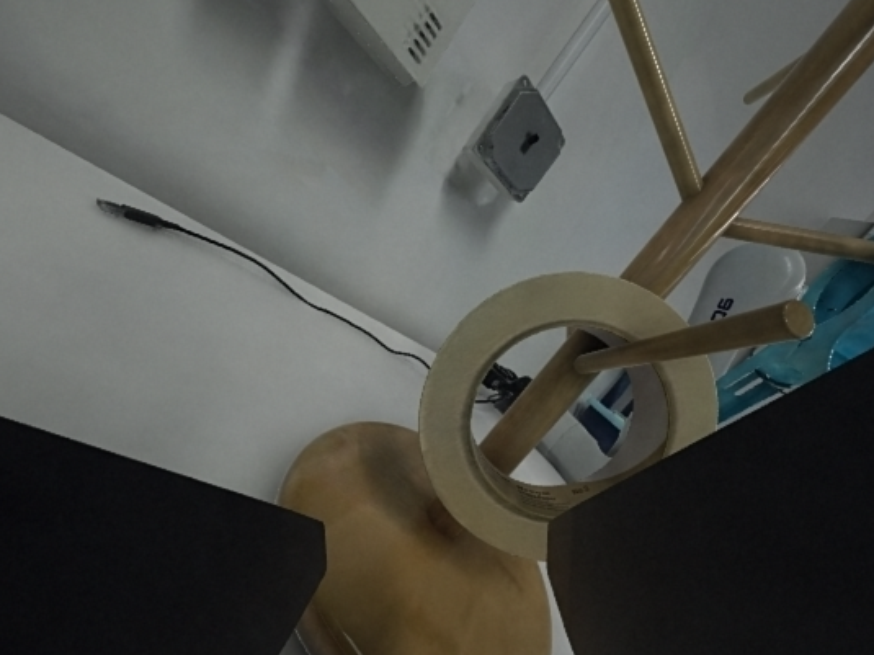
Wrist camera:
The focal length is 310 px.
Given the gripper's current pointing direction, how far ahead of the fingertips is the thin black cable (millimetres)?
Answer: 211 millimetres or so.
Given the gripper's current pointing direction, how far ahead of the fingertips is the surface at (580, 322) (millimetres)?
Answer: 53 millimetres or so.
Given the gripper's current pointing direction, how far ahead of the fingertips is the surface at (46, 399) (millimetres)?
Answer: 47 millimetres or so.
Given the gripper's current pointing direction, how far ahead of the fingertips is the surface at (188, 394) (millimetres)?
Answer: 87 millimetres or so.
camera image wise should i go up or down to be aiming at the thin black cable
Answer: The gripper should go up.
on the wrist cam picture how far up or down is the surface at (580, 322) from where the fingers aim
In millimetres, please.
Answer: Shift 47 millimetres up to line up.
